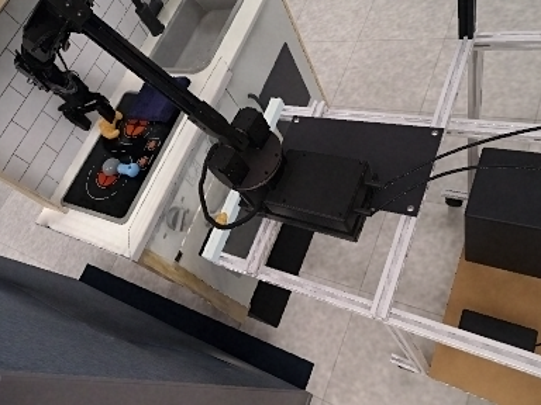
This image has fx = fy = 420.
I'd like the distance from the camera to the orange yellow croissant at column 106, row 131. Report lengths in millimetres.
~798 mm
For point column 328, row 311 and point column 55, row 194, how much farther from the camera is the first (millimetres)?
~393 mm
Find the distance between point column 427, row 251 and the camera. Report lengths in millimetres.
~1176 mm
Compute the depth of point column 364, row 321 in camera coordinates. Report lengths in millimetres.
~1151 mm
